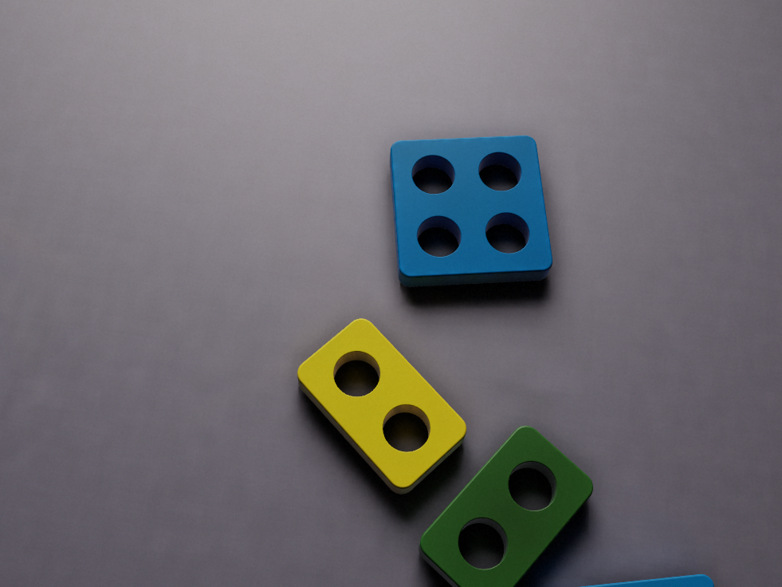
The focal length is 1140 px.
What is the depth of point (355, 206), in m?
0.34
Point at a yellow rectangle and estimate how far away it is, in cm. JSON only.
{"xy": [406, 468], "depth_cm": 30.2}
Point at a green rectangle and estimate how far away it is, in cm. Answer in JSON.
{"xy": [495, 501], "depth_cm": 29.9}
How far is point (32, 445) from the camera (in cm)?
31.0
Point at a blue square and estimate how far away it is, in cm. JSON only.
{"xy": [466, 155], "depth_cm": 34.2}
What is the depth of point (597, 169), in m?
0.35
